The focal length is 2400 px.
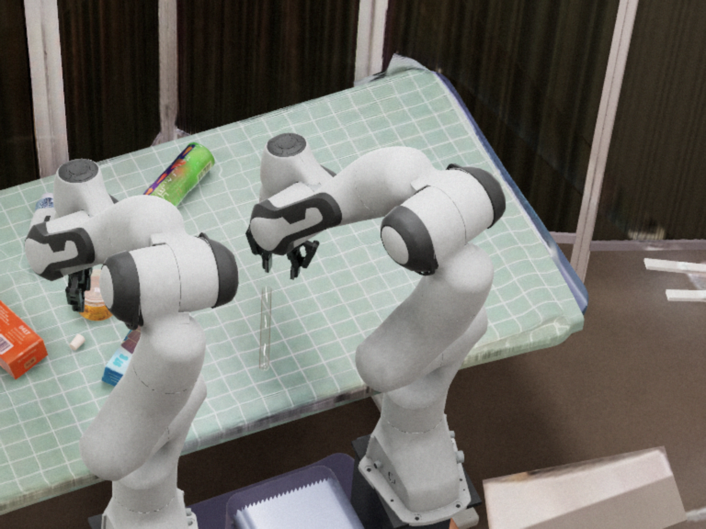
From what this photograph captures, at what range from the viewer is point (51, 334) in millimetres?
4496

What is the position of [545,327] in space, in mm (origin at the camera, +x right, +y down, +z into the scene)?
(367, 120, 4578)

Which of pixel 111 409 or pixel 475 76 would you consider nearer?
pixel 111 409

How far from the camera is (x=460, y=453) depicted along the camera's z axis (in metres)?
4.295

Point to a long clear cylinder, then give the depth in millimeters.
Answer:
[264,316], 4530 millimeters

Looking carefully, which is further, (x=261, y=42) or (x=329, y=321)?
(x=261, y=42)

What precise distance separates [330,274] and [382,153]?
77.5 cm

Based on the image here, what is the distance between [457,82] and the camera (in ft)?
16.784

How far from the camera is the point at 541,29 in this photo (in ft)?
16.361

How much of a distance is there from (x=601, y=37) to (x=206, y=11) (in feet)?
2.871

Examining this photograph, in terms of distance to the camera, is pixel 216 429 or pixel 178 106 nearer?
pixel 216 429

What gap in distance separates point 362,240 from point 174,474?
0.825 m

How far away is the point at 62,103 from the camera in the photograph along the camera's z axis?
4852 millimetres

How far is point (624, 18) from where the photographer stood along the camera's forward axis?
4922 mm

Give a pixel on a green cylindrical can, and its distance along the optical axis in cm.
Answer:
(190,158), 472.4 cm

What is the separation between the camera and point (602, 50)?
5.013 metres

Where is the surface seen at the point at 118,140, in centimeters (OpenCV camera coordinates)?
(-51.7, -27.2, 528.6)

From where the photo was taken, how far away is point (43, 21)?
468.3cm

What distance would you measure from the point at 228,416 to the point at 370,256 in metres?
0.480
